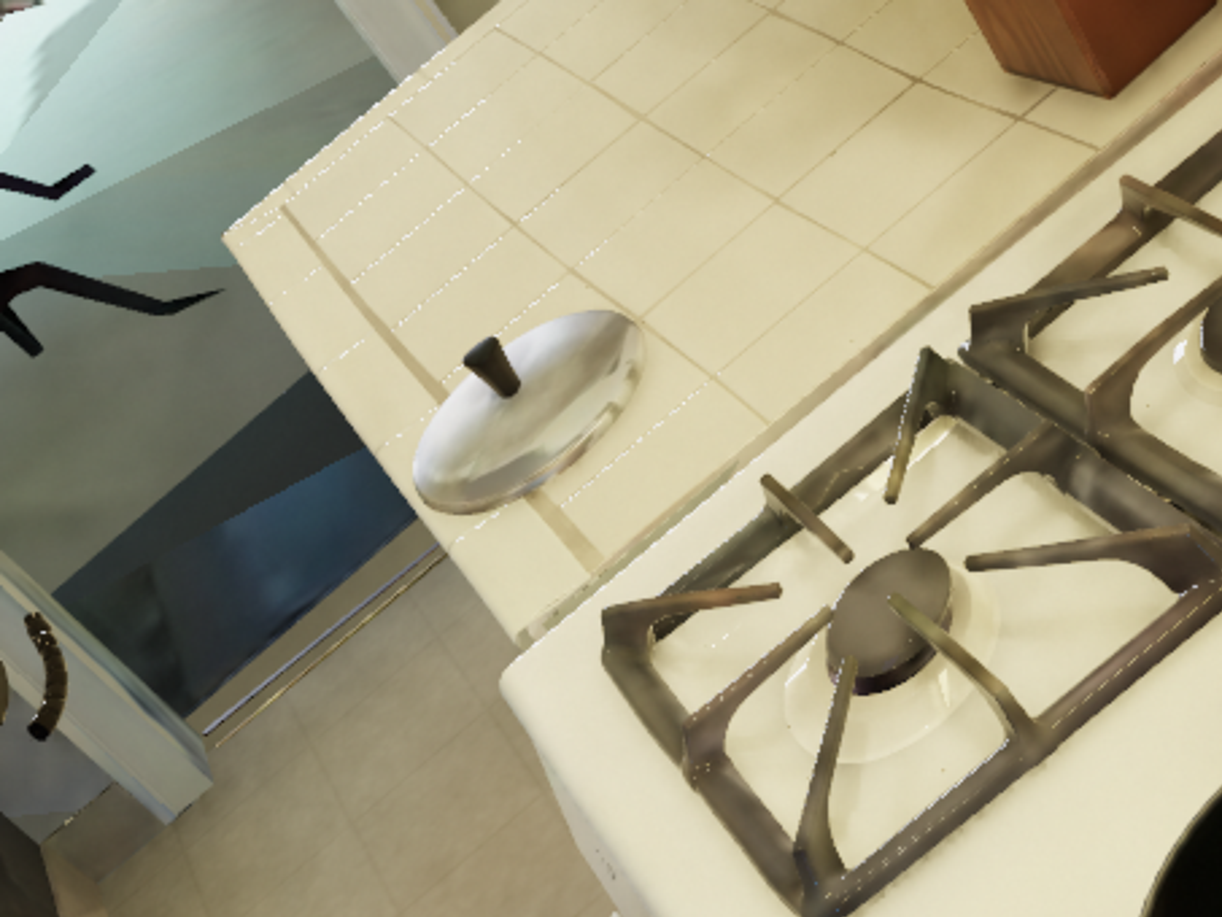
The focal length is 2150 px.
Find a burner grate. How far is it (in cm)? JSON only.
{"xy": [810, 877], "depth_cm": 84.4}
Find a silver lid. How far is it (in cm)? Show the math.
Location: (497, 454)
Edge pixels: (425, 504), (616, 312)
Span in pixels = sqrt((616 - 425)^2 + (504 - 312)^2) = 271 px
True span ≈ 15.7 cm
Depth = focal length * true span / span in pixels = 2150 * 15.7 / 271 = 124.6 cm
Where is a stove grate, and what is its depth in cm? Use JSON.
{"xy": [1107, 405], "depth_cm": 94.4}
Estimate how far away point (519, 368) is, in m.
1.249
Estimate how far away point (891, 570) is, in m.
0.966
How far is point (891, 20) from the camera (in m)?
1.326
